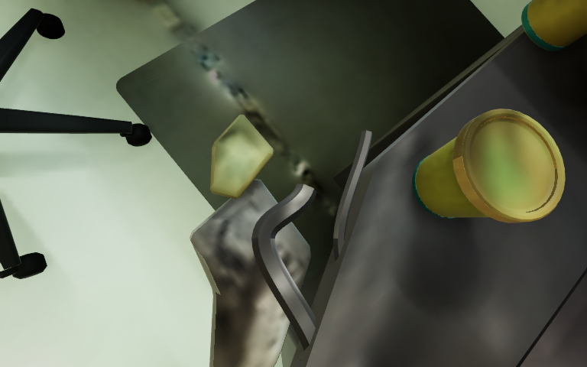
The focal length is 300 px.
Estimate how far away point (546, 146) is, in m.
0.160
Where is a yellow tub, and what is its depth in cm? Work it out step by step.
Pixel: (494, 144)
Opposite edges: (485, 217), (494, 109)
Size in pixels = √((494 − 485)² + (217 − 109)²) = 108 px
Real size ≈ 5.5 cm
Distance = focal length × real size / size in pixels = 300 × 5.5 / 108 = 15.3 cm
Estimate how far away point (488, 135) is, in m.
0.156
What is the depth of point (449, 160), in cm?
16.3
